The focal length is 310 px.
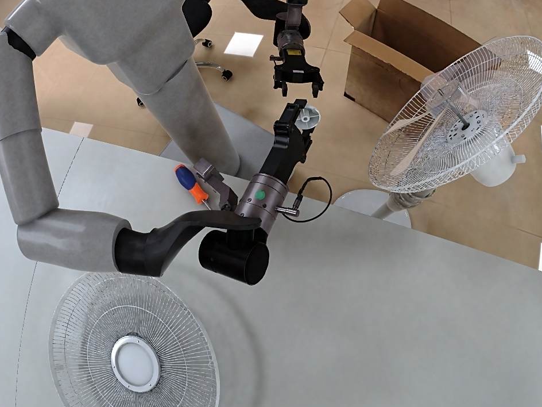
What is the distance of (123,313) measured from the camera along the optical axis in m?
0.635

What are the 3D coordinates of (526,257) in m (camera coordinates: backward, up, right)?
(-1.221, -0.275, 1.362)

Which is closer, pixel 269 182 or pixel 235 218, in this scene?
pixel 235 218

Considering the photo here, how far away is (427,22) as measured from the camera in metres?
1.040

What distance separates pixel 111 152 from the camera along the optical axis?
760mm

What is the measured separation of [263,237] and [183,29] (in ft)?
1.589

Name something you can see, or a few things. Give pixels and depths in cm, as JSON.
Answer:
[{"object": "clear fan blade", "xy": [459, 79], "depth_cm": 48.7}, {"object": "white fan stand", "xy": [471, 132], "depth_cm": 48.0}]

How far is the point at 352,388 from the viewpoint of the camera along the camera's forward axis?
0.539m

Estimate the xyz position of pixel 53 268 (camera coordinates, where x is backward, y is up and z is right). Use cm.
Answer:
(-68.8, -16.7, -60.4)

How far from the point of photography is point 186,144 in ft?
2.977

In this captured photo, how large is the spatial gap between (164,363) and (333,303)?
39.6 cm

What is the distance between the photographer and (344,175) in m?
1.459

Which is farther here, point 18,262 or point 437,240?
point 18,262

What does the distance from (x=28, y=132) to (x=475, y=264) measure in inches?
34.85

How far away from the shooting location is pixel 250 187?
0.424m

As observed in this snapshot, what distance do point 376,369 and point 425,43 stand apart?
1303 mm

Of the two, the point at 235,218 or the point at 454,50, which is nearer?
the point at 235,218

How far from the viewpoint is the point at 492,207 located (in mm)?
1322
